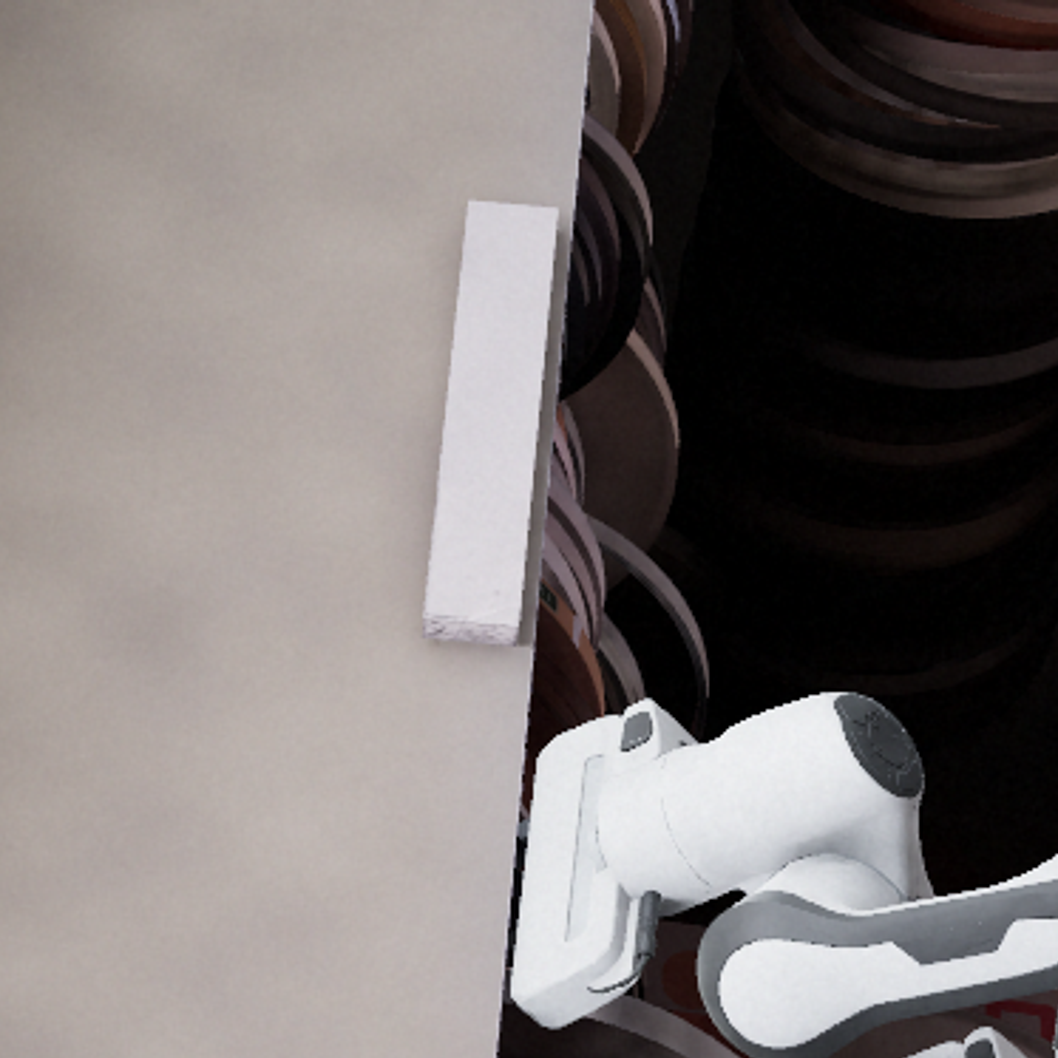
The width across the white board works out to 6 cm.
